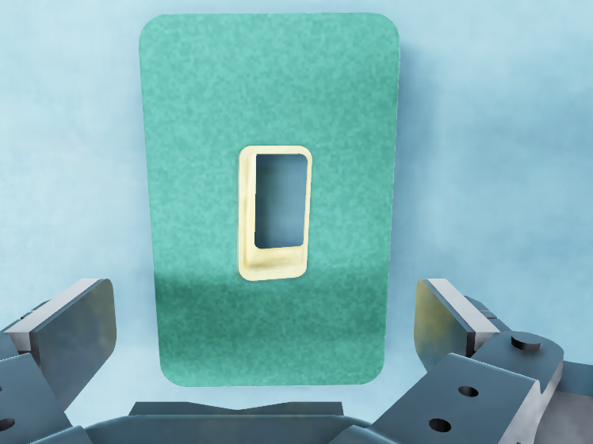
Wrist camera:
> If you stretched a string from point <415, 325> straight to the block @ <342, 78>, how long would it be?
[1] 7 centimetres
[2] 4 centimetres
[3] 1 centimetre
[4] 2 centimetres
[1] 7 centimetres
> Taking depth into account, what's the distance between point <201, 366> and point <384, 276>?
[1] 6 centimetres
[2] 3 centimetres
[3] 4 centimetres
[1] 6 centimetres
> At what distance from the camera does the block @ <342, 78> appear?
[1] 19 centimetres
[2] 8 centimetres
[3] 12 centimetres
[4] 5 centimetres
[3] 12 centimetres
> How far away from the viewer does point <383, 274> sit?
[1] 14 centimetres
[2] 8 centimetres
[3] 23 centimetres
[1] 14 centimetres
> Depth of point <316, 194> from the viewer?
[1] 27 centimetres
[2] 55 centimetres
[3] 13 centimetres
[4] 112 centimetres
[3] 13 centimetres
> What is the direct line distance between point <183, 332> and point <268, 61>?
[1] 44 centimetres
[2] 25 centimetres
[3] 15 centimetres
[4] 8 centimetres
[4] 8 centimetres
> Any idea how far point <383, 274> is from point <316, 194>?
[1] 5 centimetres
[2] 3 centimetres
[2] 3 centimetres
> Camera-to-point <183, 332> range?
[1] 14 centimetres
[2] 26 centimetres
[1] 14 centimetres
